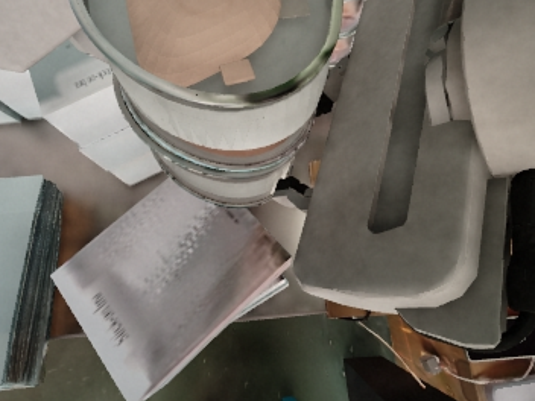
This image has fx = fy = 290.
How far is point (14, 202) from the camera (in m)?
0.439
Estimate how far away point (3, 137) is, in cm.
55.9
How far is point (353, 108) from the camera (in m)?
0.153
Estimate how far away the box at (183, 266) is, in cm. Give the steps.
True size ≈ 17.0 cm
Edge pixels: (92, 343), (249, 212)
Apparent size = √((249 − 92)² + (343 − 212)²) = 204 px
Distance from the camera = focal length × true size / apparent size = 290 × 17.0 / 204 = 24.2 cm
